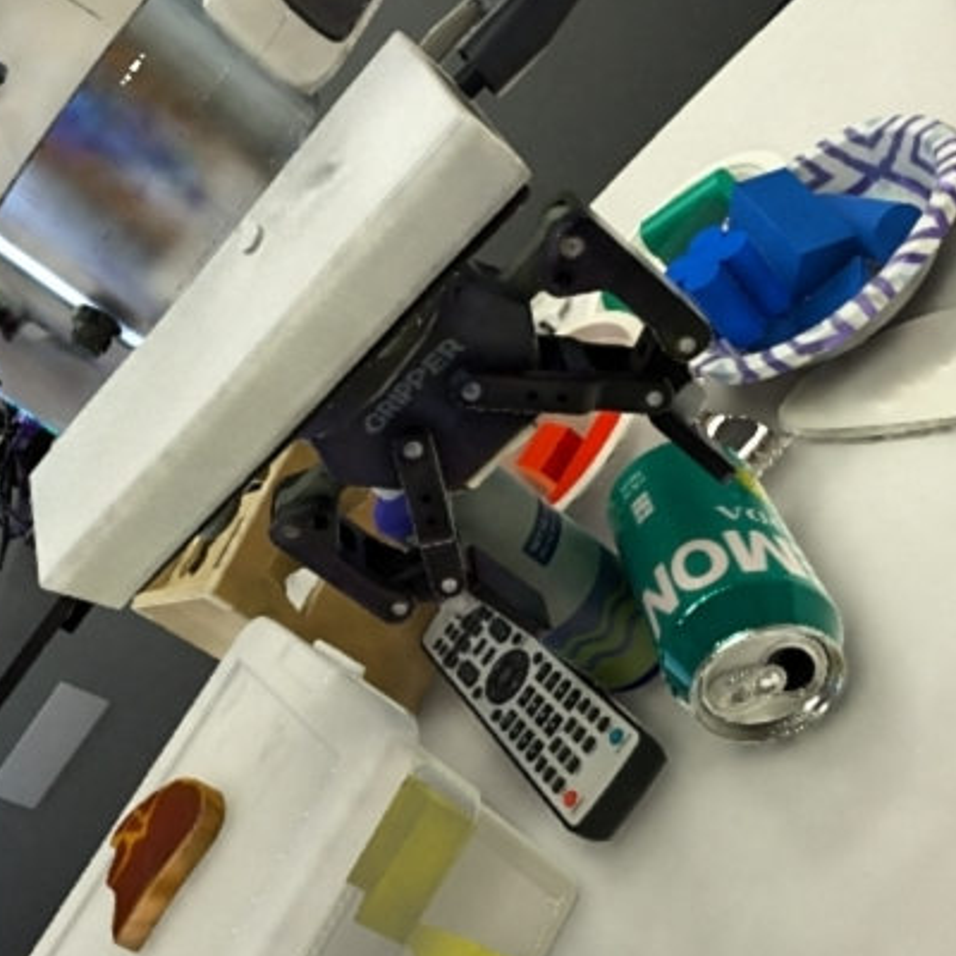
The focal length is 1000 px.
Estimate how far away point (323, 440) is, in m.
0.305
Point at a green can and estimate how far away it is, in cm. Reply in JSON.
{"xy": [699, 560], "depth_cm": 35.6}
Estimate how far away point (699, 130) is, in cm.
72.7
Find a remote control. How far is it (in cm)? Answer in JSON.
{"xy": [610, 775], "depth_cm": 39.0}
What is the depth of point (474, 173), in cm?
17.9
